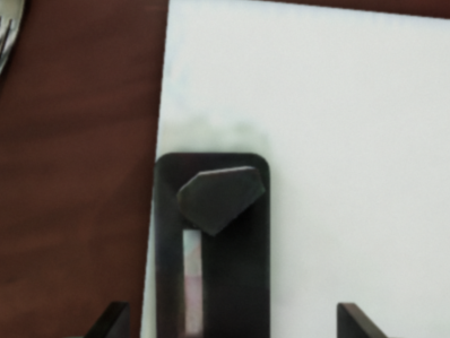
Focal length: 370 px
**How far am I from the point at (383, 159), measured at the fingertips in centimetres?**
12.1 cm.

